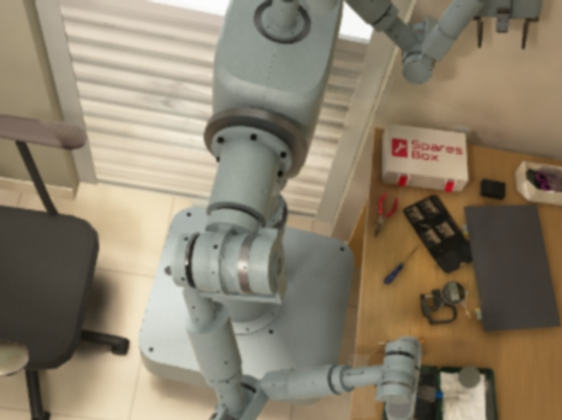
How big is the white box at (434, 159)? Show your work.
Real span ≈ 21.5 cm
Edges: (382, 153), (466, 163)
Apparent span = √((466 - 382)² + (163 - 153)²) = 85 px
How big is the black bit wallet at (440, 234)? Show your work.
Real span ≈ 20.0 cm
Edges: (419, 202), (462, 267)
Apparent span = √((462 - 419)² + (267 - 202)²) = 78 px
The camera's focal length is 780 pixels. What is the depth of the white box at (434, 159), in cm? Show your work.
Distance from the camera = focal length · real span / apparent span = 780 · 21.5 / 85 = 197.3 cm
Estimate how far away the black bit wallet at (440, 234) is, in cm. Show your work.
Distance from the camera = focal length · real span / apparent span = 780 · 20.0 / 78 = 200.0 cm
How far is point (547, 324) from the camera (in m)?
1.889
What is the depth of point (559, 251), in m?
2.002
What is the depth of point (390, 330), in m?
1.824
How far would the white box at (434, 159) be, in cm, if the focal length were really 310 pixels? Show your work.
Distance from the camera = focal length · real span / apparent span = 310 · 21.5 / 85 = 78.4 cm
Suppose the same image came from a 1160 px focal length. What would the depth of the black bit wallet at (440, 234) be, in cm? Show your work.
Distance from the camera = focal length · real span / apparent span = 1160 · 20.0 / 78 = 297.4 cm
